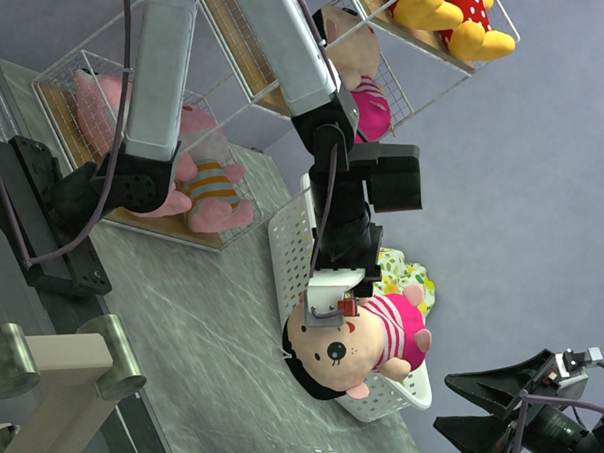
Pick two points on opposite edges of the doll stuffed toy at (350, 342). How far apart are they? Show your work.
True size ~ 18.3 cm
Edge pixels: (273, 346), (431, 339)
Size in pixels = sqrt((431 - 273)**2 + (346 - 339)**2) = 158 px
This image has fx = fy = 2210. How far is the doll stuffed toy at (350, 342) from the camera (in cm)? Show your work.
Depth = focal length * true size / size in pixels = 2210 * 18.3 / 158 = 256.0 cm
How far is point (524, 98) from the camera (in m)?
3.067
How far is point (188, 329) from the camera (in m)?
2.651
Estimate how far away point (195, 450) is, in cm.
248.1
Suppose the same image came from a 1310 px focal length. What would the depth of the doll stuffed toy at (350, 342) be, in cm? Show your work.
Depth = focal length * true size / size in pixels = 1310 * 18.3 / 158 = 151.7 cm
